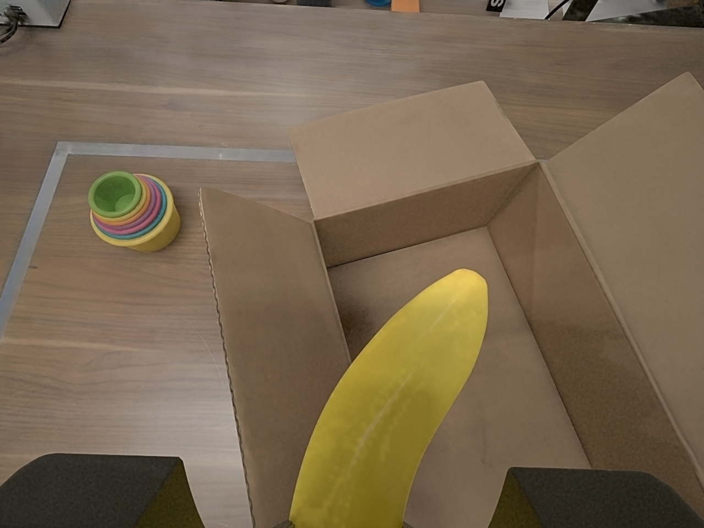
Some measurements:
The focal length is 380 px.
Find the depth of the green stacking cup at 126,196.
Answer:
Approximately 40.5 cm
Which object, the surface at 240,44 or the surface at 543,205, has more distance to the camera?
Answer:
The surface at 240,44
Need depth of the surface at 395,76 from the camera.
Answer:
Approximately 53.0 cm
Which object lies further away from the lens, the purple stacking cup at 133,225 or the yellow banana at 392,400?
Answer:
The purple stacking cup
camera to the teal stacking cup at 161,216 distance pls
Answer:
Approximately 39.7 cm
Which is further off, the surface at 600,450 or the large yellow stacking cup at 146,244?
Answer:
The large yellow stacking cup at 146,244
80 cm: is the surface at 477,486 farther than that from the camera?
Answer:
Nope
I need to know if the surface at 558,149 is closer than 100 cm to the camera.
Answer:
Yep
